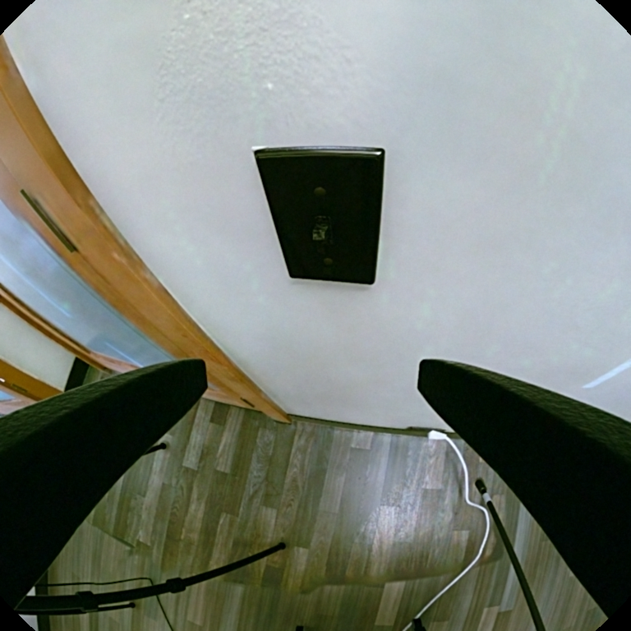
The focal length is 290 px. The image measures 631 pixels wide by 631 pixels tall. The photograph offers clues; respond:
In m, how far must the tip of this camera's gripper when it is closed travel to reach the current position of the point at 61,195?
0.235

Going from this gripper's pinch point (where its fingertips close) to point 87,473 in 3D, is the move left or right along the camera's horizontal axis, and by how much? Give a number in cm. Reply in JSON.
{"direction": "left", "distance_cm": 4.6}

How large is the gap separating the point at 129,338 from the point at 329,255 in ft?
1.973

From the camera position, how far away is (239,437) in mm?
972

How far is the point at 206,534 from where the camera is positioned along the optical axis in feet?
2.589

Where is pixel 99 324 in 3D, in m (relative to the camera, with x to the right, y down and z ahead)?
(-0.511, 0.022, 0.554)

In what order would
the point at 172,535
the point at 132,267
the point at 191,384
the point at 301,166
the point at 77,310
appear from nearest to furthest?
1. the point at 191,384
2. the point at 301,166
3. the point at 132,267
4. the point at 77,310
5. the point at 172,535

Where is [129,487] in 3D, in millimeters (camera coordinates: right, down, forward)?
(-769, 711, 881)

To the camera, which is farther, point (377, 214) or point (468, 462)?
point (468, 462)

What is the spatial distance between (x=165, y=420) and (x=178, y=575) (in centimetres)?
122.8

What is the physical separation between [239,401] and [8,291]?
2.818 ft

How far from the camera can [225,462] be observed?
0.928 metres

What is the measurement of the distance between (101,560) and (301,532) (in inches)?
37.90

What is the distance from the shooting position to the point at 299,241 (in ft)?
0.625

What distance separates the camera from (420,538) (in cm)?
72.4

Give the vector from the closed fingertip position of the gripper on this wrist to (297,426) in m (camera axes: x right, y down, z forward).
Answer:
(-0.062, 0.369, 0.875)

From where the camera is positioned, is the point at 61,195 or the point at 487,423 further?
the point at 61,195

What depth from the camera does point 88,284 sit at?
0.334m

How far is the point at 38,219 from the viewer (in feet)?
0.691

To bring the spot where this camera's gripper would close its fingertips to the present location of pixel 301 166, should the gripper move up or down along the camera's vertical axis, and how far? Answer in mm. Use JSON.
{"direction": "up", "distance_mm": 101}

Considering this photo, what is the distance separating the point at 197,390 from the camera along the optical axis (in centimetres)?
9.6

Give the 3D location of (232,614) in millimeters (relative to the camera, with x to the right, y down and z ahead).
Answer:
(-297, 1076, 614)

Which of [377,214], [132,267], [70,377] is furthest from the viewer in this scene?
[70,377]

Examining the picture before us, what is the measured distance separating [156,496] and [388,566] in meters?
0.888

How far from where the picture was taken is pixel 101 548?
0.726 meters

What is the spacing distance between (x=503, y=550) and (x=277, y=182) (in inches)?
48.60

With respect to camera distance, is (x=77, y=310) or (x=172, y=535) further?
(x=172, y=535)
